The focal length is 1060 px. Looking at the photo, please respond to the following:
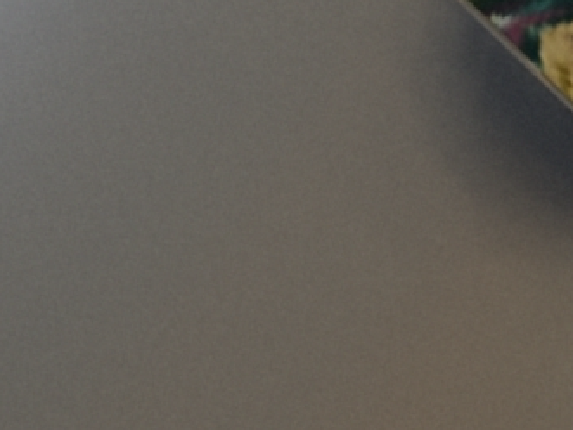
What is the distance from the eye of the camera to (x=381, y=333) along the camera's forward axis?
1.785 ft

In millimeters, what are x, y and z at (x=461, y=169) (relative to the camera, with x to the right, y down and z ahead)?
(98, -26, 597)

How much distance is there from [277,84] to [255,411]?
0.572 ft

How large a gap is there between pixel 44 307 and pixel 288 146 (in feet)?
0.51

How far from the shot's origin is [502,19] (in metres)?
0.70

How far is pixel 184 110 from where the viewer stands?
536mm

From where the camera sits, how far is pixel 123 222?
504 mm

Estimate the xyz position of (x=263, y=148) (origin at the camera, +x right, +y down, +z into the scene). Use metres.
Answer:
(-0.012, -0.034, 0.548)

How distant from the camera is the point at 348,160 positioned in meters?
0.57

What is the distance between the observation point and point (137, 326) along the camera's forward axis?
0.49m

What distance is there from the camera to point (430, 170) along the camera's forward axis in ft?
1.93

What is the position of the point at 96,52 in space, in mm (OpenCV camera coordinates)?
(-95, -80, 526)

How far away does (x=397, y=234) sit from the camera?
56.6 centimetres

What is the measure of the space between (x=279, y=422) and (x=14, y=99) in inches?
7.83

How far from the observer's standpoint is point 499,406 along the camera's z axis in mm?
560
